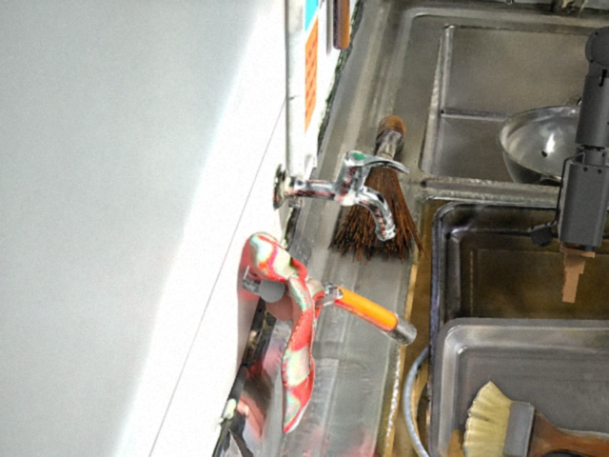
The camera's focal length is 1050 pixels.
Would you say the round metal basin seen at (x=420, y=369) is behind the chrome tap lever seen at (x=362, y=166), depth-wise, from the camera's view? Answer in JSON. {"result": true}
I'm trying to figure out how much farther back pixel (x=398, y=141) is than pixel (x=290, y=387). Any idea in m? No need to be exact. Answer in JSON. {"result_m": 0.6}
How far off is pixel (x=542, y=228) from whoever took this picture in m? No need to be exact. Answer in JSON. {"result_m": 1.2}
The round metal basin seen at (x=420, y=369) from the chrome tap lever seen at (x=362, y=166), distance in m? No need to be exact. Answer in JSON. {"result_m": 0.3}
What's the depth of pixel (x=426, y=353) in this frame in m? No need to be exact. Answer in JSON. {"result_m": 1.3}
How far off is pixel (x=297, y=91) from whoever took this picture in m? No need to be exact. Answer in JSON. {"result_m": 1.0}
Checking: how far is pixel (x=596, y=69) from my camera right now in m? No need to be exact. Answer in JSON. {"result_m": 1.2}
